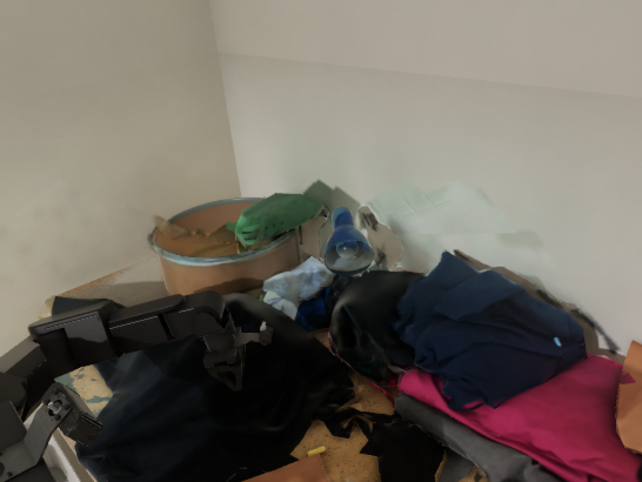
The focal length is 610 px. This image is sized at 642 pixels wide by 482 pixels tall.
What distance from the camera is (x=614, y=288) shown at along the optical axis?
1201 mm

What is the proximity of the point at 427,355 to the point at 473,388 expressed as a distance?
121mm

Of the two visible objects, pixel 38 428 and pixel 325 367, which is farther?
pixel 325 367

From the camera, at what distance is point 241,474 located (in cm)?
115.9

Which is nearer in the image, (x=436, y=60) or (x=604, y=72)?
(x=604, y=72)

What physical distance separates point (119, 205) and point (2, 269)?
41.0 cm

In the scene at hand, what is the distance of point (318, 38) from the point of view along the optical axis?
1.639 meters

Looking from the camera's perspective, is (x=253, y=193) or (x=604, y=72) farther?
(x=253, y=193)

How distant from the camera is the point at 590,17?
1076 millimetres

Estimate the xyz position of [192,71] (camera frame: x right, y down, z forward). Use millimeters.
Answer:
(-426, -552, 2025)

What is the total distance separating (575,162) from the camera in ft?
3.874

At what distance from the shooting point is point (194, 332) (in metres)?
1.141

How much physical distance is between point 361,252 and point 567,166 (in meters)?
0.520

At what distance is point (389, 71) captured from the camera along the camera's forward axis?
1.475 m

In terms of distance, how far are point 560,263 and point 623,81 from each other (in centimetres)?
37.2

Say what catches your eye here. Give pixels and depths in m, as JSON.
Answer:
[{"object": "black fabric", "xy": [374, 348], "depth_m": 1.315}, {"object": "navy blue fabric", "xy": [481, 361], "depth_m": 1.160}, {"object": "folded pink fabric", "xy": [581, 448], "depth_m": 1.026}]

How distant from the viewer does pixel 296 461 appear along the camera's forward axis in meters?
1.170

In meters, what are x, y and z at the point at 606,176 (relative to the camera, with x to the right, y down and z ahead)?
(0.501, -0.110, 1.143)
